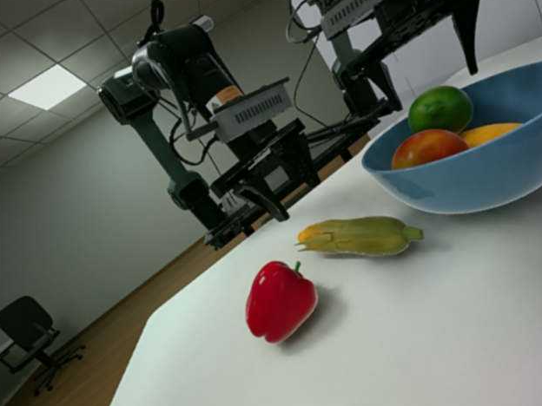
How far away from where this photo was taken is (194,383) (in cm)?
31.3

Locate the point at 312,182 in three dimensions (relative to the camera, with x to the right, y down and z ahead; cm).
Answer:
(5.9, -2.9, 33.1)

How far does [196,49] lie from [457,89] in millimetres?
307

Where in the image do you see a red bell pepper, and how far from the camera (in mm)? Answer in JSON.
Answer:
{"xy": [272, 301], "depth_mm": 256}

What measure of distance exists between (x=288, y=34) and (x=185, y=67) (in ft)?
0.629

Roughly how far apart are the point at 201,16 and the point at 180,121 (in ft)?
1.738

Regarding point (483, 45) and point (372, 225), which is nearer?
point (372, 225)

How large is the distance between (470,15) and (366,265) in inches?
11.58

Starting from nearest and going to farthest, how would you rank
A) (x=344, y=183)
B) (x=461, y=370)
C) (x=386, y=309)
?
(x=461, y=370) < (x=386, y=309) < (x=344, y=183)

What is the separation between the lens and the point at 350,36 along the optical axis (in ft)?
3.333

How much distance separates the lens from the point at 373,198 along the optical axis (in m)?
0.425

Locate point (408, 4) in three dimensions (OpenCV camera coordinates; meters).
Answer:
(0.151, -0.218, 0.256)

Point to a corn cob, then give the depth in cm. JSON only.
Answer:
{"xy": [367, 234], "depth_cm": 27.9}

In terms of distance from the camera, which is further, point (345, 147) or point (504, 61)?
point (345, 147)

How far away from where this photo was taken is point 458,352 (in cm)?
17.2

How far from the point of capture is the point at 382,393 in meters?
0.179

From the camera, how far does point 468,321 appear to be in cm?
18.3

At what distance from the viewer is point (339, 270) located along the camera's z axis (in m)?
0.323

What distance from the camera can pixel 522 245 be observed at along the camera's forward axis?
204mm
